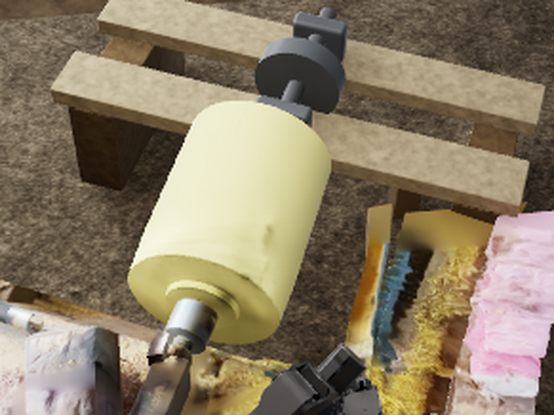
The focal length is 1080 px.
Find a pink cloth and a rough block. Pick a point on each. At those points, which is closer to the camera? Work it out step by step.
Pink cloth: pixel (505, 315), depth ≈ 233.5 cm
Rough block: pixel (79, 360), depth ≈ 203.1 cm
Depths: 203.1 < 233.5
Closer: rough block
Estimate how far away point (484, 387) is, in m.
2.23
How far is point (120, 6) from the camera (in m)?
2.93
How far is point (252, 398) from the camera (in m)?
2.16
